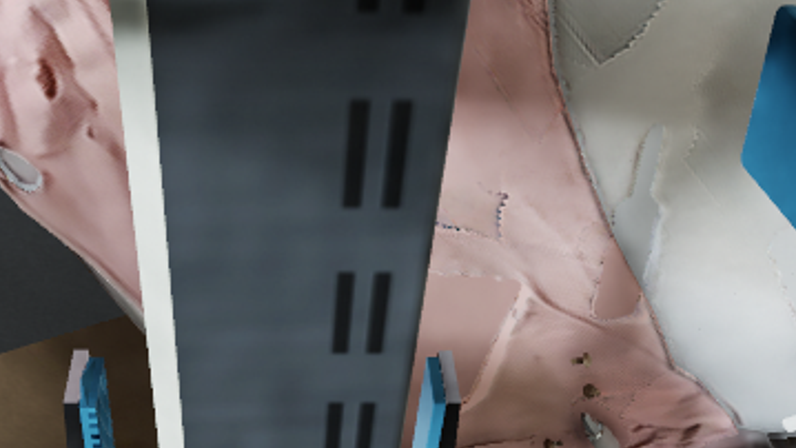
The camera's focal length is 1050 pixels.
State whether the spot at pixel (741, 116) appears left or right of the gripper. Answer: Looks like right.
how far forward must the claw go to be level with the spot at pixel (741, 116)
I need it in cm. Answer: 24.5 centimeters more.
